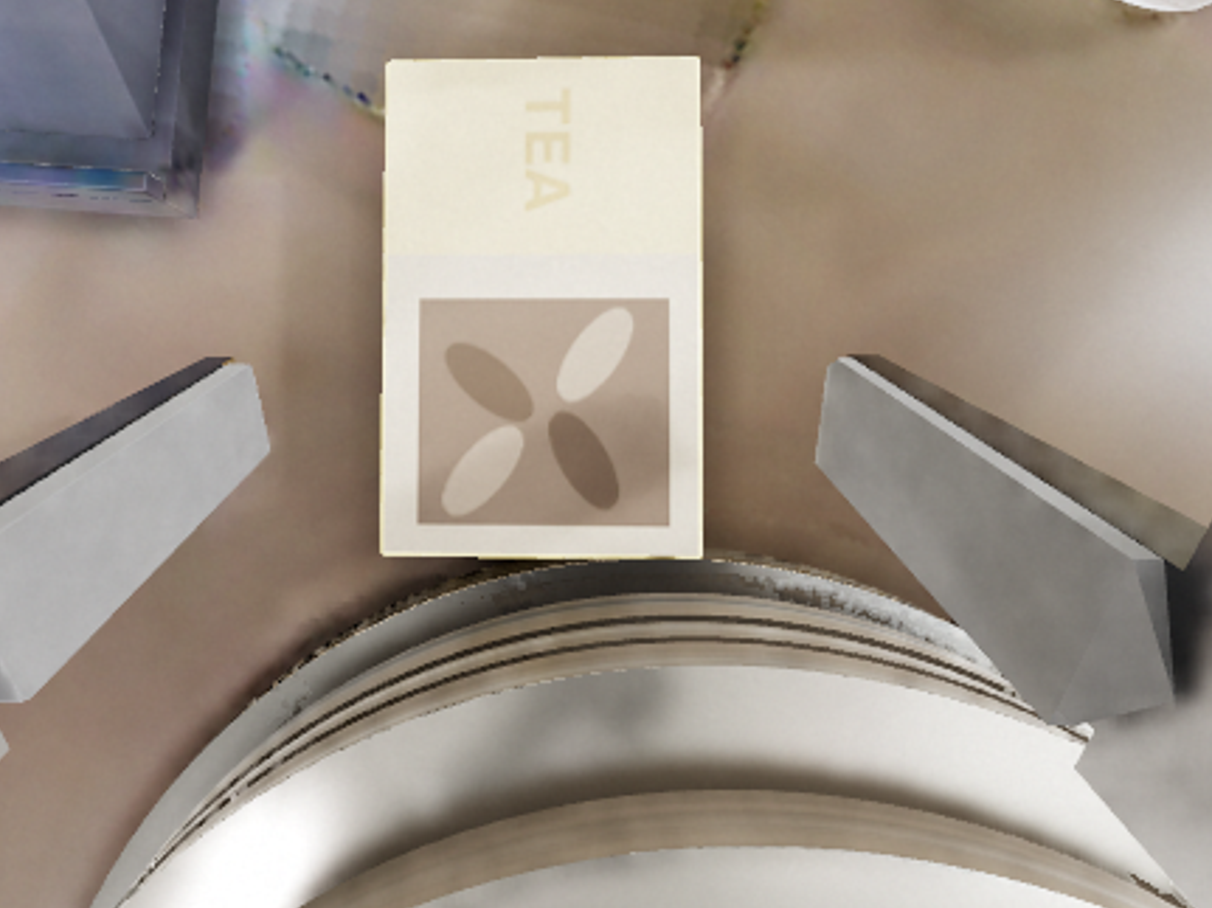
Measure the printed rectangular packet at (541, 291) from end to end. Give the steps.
True span ~ 8.9 cm
Opposite edges: (541, 59), (541, 556)
Span in the image = 556 - 59 = 497 px
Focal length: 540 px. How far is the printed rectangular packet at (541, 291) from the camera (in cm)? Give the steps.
Distance from the camera = focal length * true span / span in the image = 540 * 8.9 / 497 = 9.7 cm
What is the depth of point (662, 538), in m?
0.10
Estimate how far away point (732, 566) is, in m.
0.10
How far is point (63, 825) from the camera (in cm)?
11.8
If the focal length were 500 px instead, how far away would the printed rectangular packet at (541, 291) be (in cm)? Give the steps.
Distance from the camera = focal length * true span / span in the image = 500 * 8.9 / 497 = 9.0 cm
